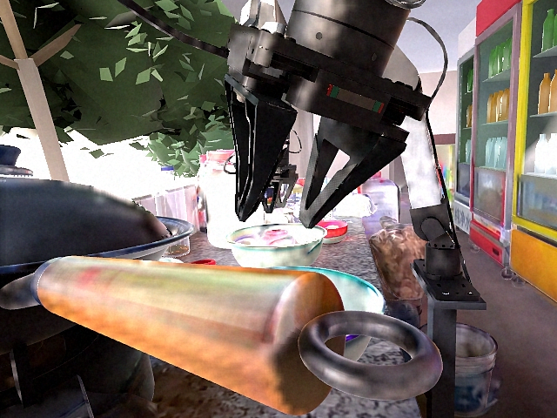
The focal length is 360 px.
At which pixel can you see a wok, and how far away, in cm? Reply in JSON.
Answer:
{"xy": [266, 324], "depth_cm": 7.5}

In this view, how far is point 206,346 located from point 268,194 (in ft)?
4.581

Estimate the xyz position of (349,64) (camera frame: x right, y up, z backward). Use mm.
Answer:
(34, 69, -169)

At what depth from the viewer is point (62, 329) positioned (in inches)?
10.96

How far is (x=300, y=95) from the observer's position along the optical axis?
0.543ft

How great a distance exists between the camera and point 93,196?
1.002 ft

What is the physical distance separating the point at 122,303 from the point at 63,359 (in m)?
0.312

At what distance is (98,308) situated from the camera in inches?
4.88

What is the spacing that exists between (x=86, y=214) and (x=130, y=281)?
18.4 centimetres

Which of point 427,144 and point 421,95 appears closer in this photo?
point 421,95

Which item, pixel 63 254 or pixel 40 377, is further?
pixel 40 377

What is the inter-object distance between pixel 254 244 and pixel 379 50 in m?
0.774

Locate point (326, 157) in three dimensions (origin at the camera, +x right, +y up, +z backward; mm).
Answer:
(32, 35, -240)

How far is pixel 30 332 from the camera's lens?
0.792ft

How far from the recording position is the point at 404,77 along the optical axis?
2.015ft

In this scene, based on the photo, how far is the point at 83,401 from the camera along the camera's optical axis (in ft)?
0.839

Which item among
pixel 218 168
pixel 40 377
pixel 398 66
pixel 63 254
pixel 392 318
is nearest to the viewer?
pixel 392 318

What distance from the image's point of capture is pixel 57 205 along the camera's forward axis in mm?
264
